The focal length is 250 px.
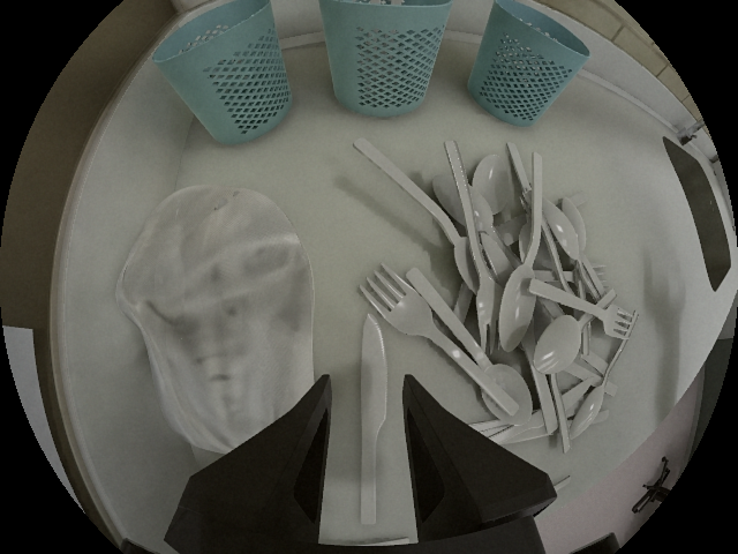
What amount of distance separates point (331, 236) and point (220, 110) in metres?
0.13

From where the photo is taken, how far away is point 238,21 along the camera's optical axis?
11.5 cm

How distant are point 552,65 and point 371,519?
36.6 cm

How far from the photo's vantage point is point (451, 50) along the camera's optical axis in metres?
0.22

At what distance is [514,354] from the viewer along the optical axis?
0.15m

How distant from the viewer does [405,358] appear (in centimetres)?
15.4

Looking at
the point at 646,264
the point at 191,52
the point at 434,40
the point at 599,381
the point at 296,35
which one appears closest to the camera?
the point at 191,52

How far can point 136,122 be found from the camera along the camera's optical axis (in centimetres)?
11.1

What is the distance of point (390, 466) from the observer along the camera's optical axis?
14.0 cm

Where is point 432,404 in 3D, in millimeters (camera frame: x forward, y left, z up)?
(74, -21, -42)

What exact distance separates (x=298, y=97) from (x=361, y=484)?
323 millimetres

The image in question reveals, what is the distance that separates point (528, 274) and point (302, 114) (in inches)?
8.63

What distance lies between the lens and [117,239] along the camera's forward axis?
107 millimetres

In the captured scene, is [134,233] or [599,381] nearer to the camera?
[134,233]

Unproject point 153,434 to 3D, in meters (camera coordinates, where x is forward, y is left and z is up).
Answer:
(0.103, 0.144, -0.105)

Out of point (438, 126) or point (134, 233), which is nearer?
point (134, 233)

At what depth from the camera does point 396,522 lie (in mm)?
129
